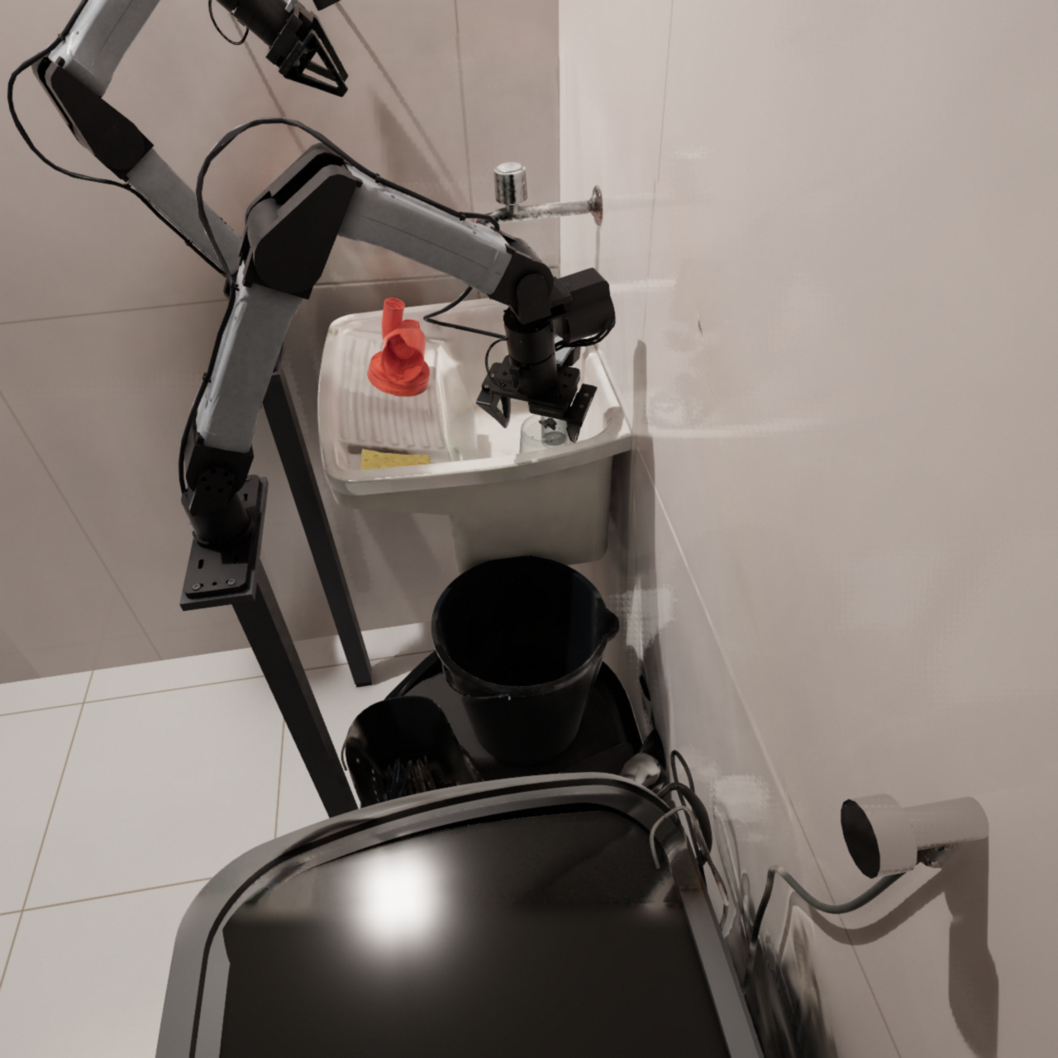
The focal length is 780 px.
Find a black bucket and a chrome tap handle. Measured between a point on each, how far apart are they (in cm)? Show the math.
Black bucket: at (536, 689), depth ≈ 104.4 cm
Chrome tap handle: at (507, 176), depth ≈ 101.4 cm
Offset in the image plane ≈ 67.7 cm
Depth offset = 104.4 − 101.4 = 3.0 cm
Total distance = √(offset in the image plane² + depth offset²) = √(67.7² + 3.0²) = 67.8 cm
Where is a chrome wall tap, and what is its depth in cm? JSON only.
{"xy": [587, 206], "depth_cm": 107.1}
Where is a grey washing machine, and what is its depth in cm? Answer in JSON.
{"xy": [192, 1030], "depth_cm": 65.2}
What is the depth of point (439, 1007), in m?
0.652
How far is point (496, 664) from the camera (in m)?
1.346
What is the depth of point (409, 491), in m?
1.097
